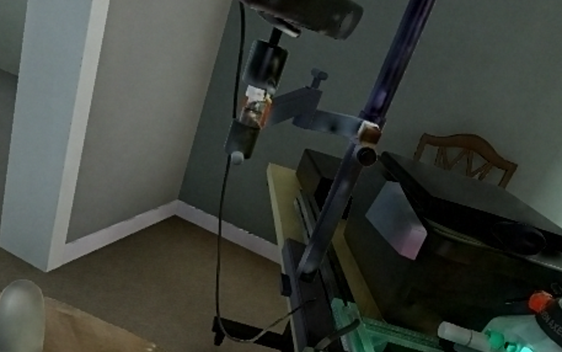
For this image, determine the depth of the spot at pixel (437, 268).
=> About 0.799m.
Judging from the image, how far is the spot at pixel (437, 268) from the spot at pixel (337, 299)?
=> About 0.156m.
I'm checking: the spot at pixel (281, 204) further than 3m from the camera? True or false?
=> False.
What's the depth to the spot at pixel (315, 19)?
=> About 0.393m.
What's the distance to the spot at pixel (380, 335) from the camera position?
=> About 0.773m.
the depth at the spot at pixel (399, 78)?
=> About 0.788m.
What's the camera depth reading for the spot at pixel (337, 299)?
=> About 0.829m.
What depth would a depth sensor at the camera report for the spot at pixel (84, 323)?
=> About 0.539m.
